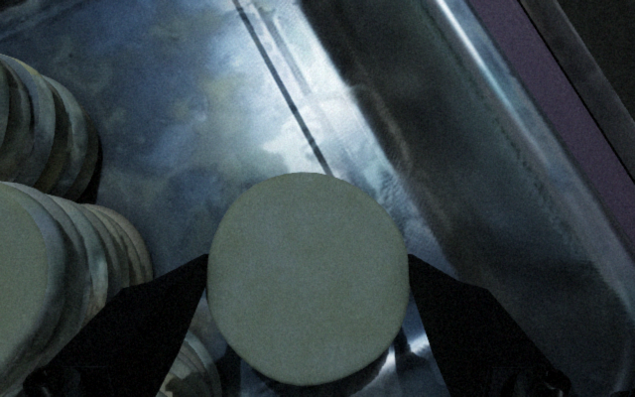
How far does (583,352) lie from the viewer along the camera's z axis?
0.354 feet

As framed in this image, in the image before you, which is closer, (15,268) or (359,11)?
(15,268)

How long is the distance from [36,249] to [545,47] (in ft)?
0.795

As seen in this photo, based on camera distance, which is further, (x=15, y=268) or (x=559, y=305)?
(x=559, y=305)

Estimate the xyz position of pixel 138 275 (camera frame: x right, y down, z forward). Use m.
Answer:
(-0.080, 0.034, 0.146)

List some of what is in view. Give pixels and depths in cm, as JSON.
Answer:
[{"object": "pale dough round", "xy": [303, 239], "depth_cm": 11.6}]

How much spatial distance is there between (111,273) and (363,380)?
11.8 cm

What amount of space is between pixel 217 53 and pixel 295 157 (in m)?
0.072

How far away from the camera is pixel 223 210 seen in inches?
6.53

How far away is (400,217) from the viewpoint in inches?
6.51

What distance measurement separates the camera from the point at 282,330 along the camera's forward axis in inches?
4.40

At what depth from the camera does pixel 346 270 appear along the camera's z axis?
11.5cm

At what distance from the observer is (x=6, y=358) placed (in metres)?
0.091

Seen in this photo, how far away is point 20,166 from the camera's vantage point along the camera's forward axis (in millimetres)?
129

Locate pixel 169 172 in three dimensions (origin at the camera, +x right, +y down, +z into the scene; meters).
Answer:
(-0.076, -0.014, 0.169)

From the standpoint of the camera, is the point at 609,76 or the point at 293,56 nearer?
the point at 293,56

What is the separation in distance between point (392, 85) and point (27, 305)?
15.9 centimetres

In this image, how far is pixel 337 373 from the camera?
110mm
